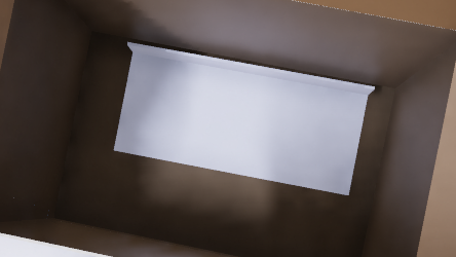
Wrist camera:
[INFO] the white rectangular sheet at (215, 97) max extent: 90 millimeters
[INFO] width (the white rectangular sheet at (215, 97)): 40 millimeters
